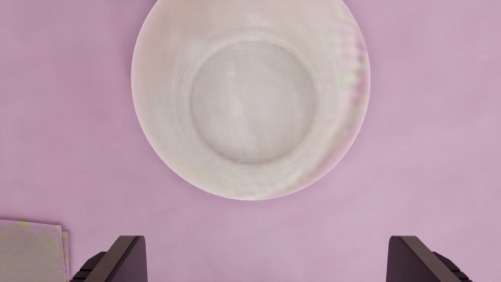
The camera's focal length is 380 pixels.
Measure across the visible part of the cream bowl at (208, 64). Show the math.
Actual size ≈ 9.9 cm
Edges: (133, 100), (368, 100)
Size in pixels = 368 − 133 = 235 px
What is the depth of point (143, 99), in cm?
15.6
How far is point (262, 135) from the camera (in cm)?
15.1
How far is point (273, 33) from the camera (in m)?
0.138
